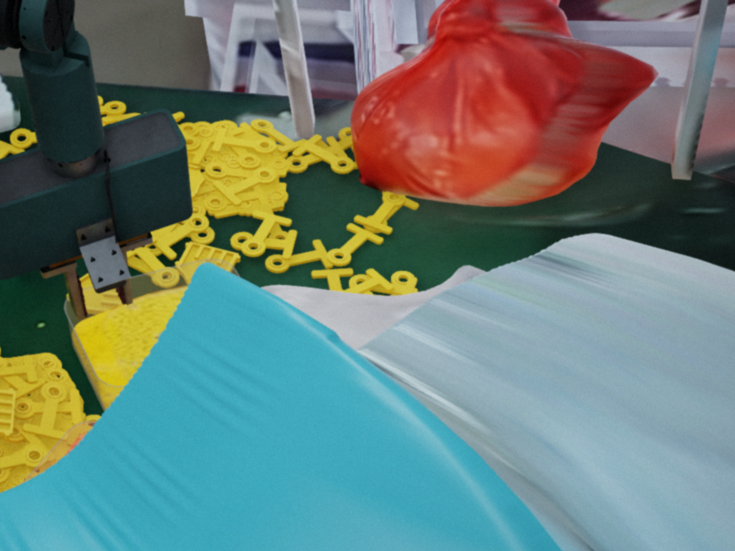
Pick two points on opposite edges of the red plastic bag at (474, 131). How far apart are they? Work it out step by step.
Real size ≈ 20.2 cm
Edge pixels: (427, 198), (561, 10)
Apparent size = sqrt((561 - 427)^2 + (198 - 10)^2) = 231 px
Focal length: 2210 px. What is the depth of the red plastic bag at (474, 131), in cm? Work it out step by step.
Distance from the camera = focal length * real size / apparent size = 2210 * 20.2 / 231 = 193.3 cm
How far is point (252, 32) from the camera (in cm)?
256.3
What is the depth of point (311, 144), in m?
1.927
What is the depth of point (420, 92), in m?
1.847
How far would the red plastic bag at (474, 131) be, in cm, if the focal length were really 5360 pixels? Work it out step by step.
Distance from the camera = focal length * real size / apparent size = 5360 * 20.2 / 231 = 468.7 cm
